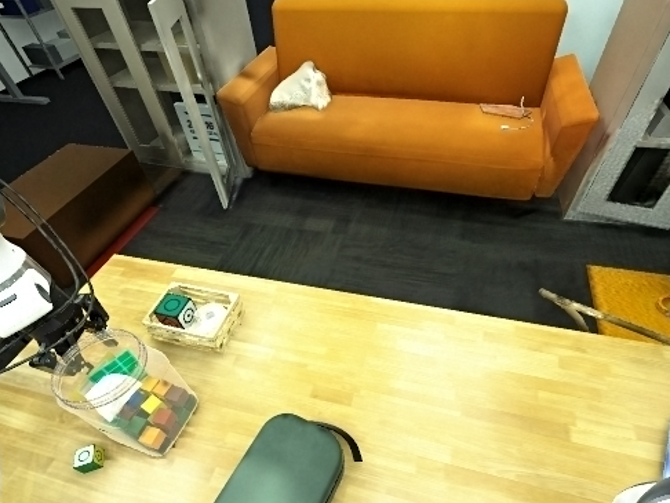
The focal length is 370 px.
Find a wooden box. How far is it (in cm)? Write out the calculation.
Position in the image: (222, 339)
Edge pixels: (153, 306), (238, 326)
Apparent span = √((238 - 153)² + (326 - 306)²) = 87 px
Actual span ≈ 17.2 cm
Distance from the camera = focal length × actual span / apparent span = 370 × 17.2 / 87 = 73.1 cm
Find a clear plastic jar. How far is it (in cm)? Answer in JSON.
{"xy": [117, 400], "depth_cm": 49.6}
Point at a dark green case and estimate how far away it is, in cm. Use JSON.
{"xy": [286, 456], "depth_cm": 52.5}
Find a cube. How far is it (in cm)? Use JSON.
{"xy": [91, 460], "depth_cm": 58.5}
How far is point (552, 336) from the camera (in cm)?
72.2
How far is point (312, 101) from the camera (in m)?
2.159
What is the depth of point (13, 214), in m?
1.774
